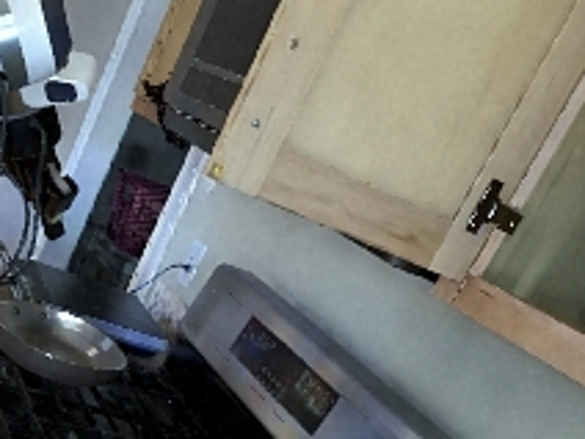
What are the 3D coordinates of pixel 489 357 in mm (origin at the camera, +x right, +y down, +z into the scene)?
(296, 214, 1316)

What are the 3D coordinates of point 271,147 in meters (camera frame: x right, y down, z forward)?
(-0.022, -0.066, 0.811)

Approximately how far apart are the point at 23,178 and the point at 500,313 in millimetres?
541

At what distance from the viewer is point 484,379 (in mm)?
1308

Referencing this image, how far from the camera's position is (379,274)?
1.574 m

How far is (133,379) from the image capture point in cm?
169.5

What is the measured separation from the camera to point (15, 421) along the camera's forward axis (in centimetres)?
126.7

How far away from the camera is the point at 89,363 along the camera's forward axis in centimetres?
153.7

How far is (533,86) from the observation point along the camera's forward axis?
0.939 metres

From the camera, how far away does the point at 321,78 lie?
32.29 inches

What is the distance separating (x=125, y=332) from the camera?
69.29 inches

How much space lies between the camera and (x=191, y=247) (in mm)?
2160

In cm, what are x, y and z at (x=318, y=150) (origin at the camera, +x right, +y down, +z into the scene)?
(2.2, -6.5, 84.3)
